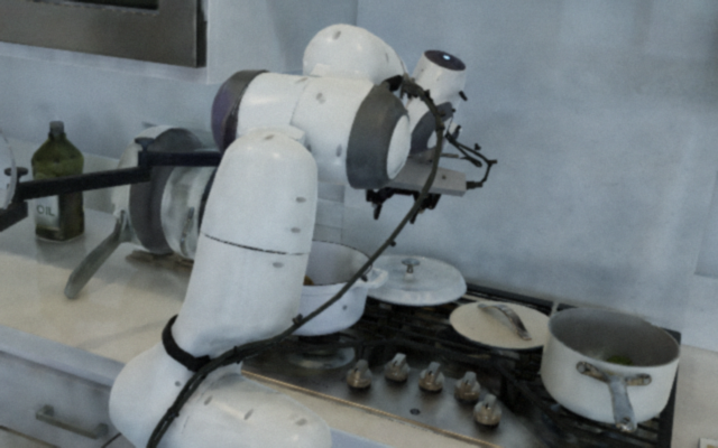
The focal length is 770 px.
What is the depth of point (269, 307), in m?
0.723
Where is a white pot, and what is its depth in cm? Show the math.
Location: (576, 367)
Edge pixels: (544, 345), (671, 387)
Apparent span = √((671 − 544)² + (387 − 345)²) = 134 px
Actual span ≈ 19.2 cm
Depth = focal length × actual span / apparent span = 770 × 19.2 / 134 = 110.3 cm
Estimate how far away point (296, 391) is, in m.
1.275
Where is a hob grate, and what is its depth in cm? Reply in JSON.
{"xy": [518, 389], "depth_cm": 124.1}
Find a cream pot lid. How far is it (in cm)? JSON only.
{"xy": [518, 334], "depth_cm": 139.3}
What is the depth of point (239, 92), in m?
0.800
